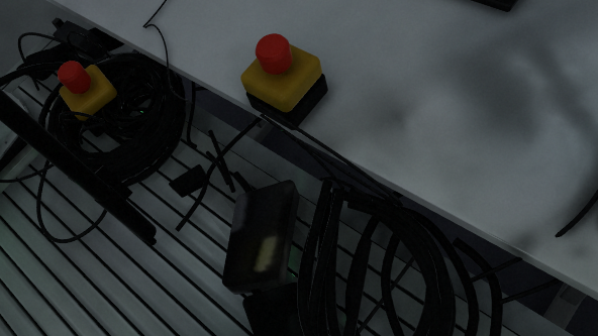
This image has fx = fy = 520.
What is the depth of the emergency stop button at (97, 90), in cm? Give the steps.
Actual span ≈ 8.3 cm
Edge pixels: (62, 84), (118, 95)
Span in the image = √((118 − 62)² + (95 − 84)²) = 57 px
Distance from the camera = focal length × actual span ÷ span in the image = 520 × 8.3 ÷ 57 = 75.7 cm
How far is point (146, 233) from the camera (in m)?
0.661
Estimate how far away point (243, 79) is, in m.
0.622
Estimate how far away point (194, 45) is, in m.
0.771
